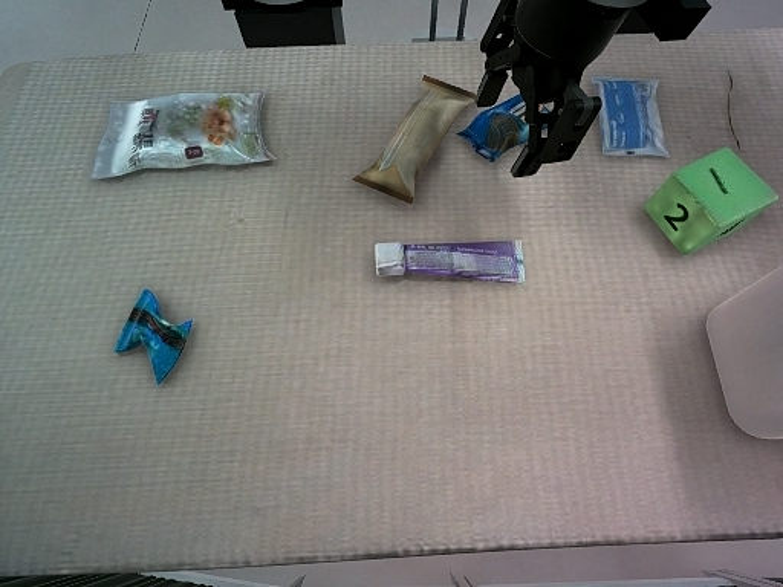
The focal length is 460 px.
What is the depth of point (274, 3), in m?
0.645
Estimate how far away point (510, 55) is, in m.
0.394
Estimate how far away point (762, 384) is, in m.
0.389
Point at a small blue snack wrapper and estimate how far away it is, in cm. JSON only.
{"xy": [156, 338], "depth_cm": 44.8}
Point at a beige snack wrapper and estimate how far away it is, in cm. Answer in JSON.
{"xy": [418, 138], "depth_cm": 52.4}
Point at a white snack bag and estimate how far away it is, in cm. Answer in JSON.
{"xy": [175, 119], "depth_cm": 54.9}
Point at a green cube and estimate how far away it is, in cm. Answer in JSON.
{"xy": [678, 207], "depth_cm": 47.6}
